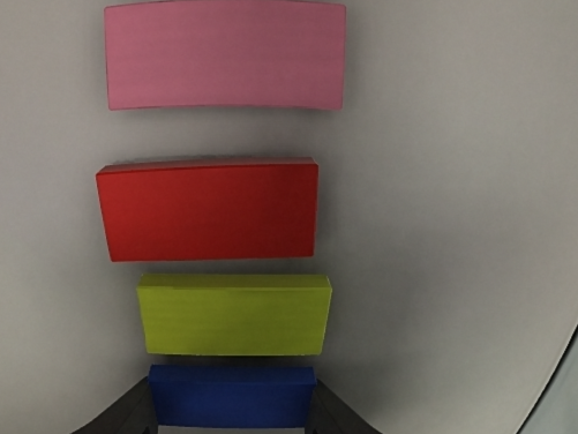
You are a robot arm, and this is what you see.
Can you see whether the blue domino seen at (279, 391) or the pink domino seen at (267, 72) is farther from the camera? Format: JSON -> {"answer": "blue domino"}
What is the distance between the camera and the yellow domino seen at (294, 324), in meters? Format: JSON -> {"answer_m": 0.089}
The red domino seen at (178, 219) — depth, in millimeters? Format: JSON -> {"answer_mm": 75}
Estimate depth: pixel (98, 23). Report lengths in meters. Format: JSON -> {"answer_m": 0.064}
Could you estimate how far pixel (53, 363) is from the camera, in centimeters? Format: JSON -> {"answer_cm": 9.5}
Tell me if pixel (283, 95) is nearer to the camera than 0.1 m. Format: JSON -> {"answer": true}
